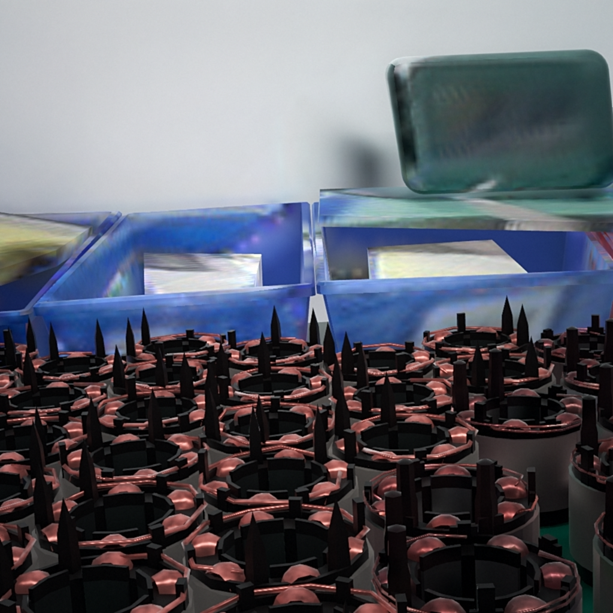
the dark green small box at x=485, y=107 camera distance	0.608 metres
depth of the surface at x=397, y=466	0.284 metres
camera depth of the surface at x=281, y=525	0.291 metres
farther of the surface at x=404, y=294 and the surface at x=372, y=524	The surface at x=404, y=294
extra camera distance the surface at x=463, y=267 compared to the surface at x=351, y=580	0.349 metres
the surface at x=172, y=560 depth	0.267 metres
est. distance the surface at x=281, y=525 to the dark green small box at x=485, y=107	0.376 metres
